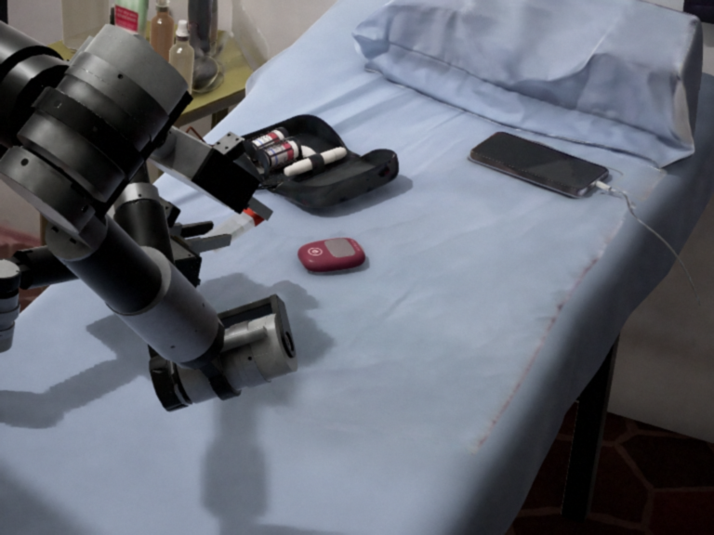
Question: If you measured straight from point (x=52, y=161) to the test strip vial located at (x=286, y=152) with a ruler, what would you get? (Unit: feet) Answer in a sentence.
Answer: The distance is about 3 ft.

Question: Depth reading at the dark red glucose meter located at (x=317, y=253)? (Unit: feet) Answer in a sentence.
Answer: The camera is 8 ft from the dark red glucose meter located at (x=317, y=253).

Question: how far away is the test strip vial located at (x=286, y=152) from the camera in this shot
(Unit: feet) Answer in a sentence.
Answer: That's 8 ft.

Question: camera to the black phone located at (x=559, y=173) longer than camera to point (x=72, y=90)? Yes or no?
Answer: yes

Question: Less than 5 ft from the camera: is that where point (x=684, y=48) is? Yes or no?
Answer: no

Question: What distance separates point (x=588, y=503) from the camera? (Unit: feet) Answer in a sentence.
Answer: Its depth is about 10 ft.

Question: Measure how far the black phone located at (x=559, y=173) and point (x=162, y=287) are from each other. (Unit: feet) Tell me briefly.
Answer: Roughly 3 ft.

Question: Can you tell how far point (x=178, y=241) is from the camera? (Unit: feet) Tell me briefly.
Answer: Maybe 7 ft.

